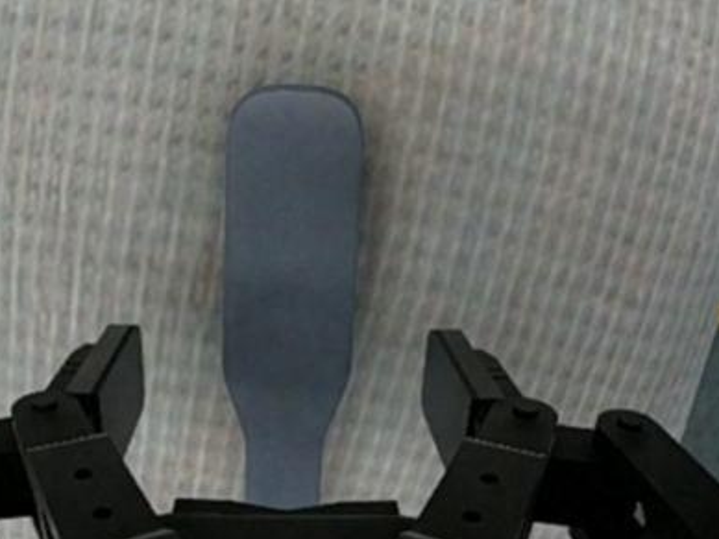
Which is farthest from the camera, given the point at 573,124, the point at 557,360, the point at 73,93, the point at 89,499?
the point at 557,360

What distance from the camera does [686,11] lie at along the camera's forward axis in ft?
0.69

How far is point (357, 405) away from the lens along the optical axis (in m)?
0.24

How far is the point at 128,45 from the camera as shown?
196 millimetres

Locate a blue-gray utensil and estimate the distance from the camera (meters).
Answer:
(267, 178), 0.182 meters

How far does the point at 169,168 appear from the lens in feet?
0.69

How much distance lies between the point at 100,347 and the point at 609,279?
0.18 m

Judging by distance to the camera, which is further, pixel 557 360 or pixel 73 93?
pixel 557 360

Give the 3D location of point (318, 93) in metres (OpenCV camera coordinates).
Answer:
(-0.011, -0.048, 0.177)

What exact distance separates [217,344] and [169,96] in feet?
0.28

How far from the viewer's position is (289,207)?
0.19 meters

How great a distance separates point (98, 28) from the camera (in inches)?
7.60

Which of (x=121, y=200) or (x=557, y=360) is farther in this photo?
(x=557, y=360)

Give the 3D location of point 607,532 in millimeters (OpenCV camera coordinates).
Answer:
(46, 47, 109)

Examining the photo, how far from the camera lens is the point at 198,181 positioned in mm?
212

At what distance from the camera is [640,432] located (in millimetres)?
106

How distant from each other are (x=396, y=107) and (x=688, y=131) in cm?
11.1

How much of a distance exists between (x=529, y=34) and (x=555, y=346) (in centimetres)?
11.3
